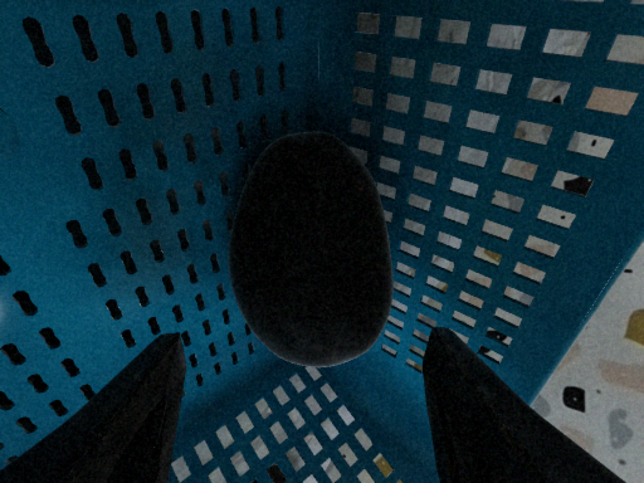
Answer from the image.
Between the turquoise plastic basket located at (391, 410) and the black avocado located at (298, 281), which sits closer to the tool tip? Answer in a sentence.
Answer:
The black avocado — that one's closer.
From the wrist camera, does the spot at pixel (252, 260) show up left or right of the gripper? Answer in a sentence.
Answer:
I'm going with left.
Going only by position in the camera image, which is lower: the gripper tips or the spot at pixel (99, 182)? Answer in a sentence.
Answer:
The gripper tips are lower in the camera image.
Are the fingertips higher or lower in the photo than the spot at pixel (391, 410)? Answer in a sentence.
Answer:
The fingertips are higher in the photo.
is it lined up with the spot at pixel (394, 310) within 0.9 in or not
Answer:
No.
